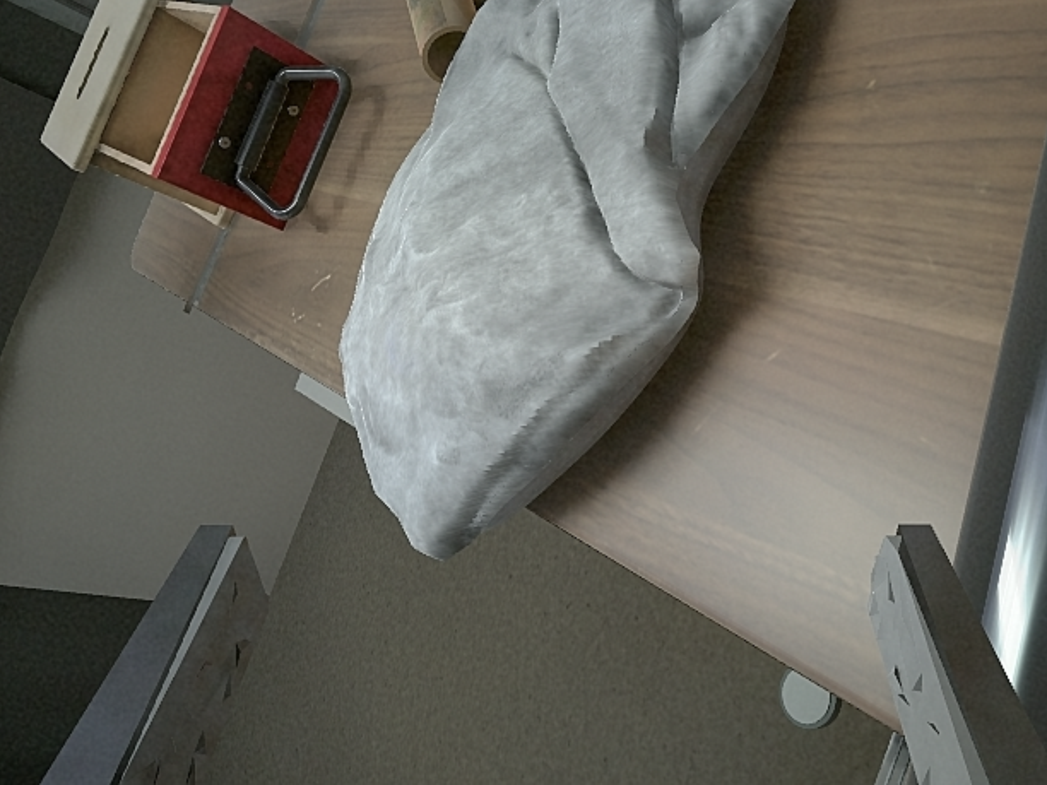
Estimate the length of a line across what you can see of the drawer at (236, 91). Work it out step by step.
Actual size ≈ 11.4 cm
Edges: (193, 193), (264, 27)
Size in the image = √((264 − 193)² + (193 − 27)²) = 181 px
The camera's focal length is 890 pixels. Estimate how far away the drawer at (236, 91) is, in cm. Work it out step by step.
Distance = focal length × actual size / size in the image = 890 × 11.4 / 181 = 56.1 cm
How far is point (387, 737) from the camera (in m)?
1.762
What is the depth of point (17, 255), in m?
1.685
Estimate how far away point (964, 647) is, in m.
0.104
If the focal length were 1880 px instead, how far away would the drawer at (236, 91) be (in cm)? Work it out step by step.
Distance = focal length × actual size / size in the image = 1880 × 11.4 / 181 = 118.4 cm
